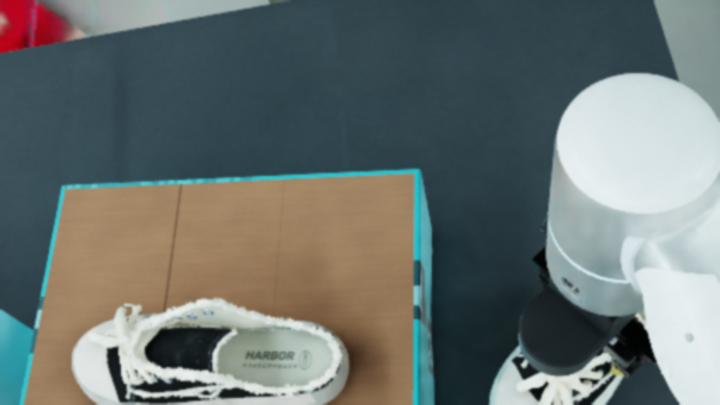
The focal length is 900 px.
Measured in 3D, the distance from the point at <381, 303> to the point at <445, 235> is 20.8 cm.
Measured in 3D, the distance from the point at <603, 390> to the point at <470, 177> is 32.1 cm.
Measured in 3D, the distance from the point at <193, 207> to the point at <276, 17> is 39.4 cm.
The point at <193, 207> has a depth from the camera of 96.1 cm.
